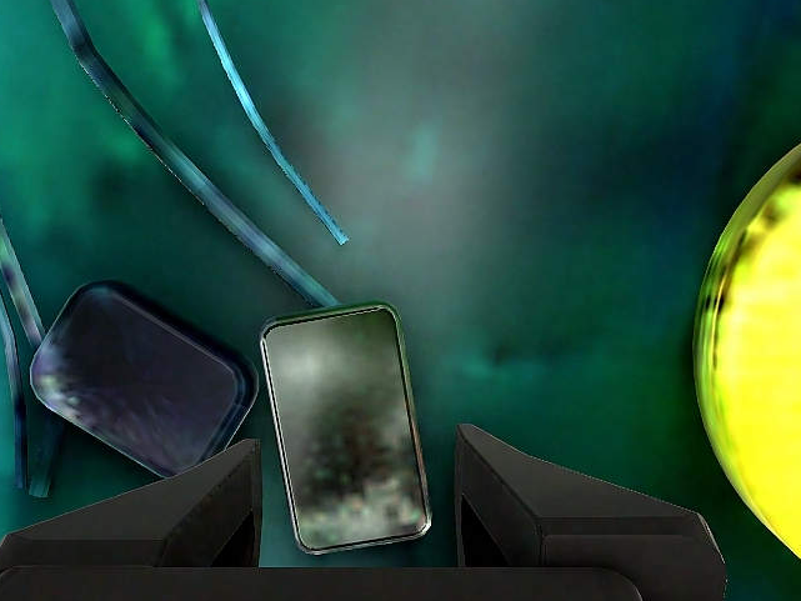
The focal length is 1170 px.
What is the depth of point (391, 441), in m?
0.21
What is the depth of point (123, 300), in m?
0.20
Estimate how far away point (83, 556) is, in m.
0.12
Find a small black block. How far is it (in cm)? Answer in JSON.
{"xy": [120, 337], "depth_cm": 20.6}
